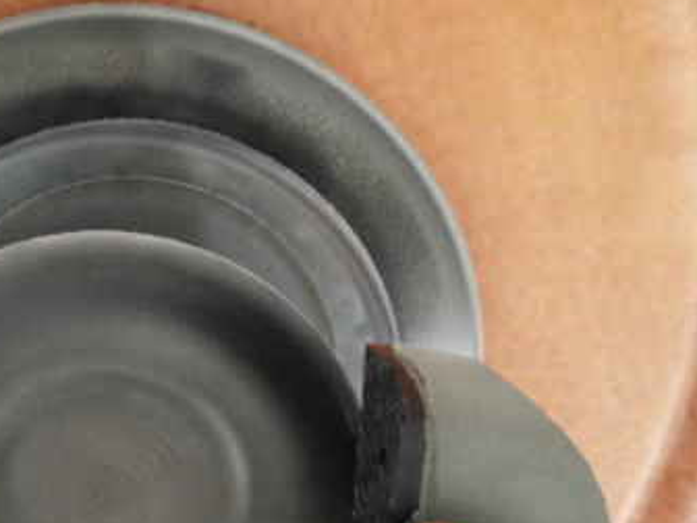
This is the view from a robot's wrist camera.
Pick the nearer of the point at [108, 505] and the point at [650, 106].
[A] the point at [650, 106]
[B] the point at [108, 505]
Answer: [B]
Find which of the point at [639, 474] and the large burner ring located at [133, 73] lies farther from the camera.
[A] the point at [639, 474]
[B] the large burner ring located at [133, 73]
Answer: [A]
Say how far the point at [447, 187] is from the large burner ring located at [133, 73].
[A] 2.4 inches
[B] 7.0 inches
[C] 4.1 inches
[D] 12.0 inches
Answer: [A]
Find the distance between the point at [447, 187] and the camera.
[A] 15.1 inches
[B] 3.4 inches
[C] 7.2 inches
[D] 1.6 inches
Answer: [C]
Depth of the point at [289, 13] from the viewer?
[A] 6.7 inches
[B] 4.1 inches
[C] 10.9 inches
Answer: [A]
Let me know the depth of the point at [575, 281].
[A] 7.6 inches
[B] 4.5 inches
Answer: [A]
